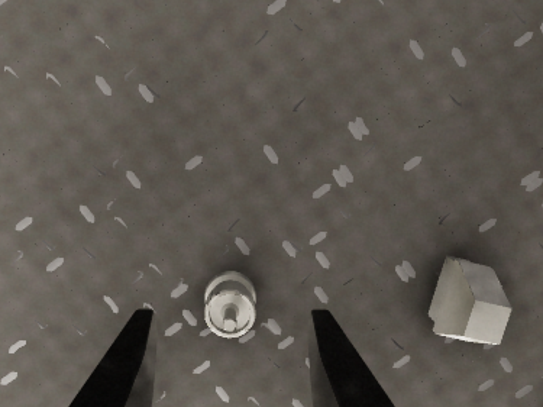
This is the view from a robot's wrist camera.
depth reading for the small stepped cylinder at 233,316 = 14.0 cm
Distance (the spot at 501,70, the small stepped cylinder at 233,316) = 9.8 cm
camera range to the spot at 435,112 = 15.3 cm
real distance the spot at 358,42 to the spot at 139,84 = 6.0 cm
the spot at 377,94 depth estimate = 15.1 cm
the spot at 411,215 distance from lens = 15.8 cm
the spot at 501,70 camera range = 15.2 cm
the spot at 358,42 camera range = 14.8 cm
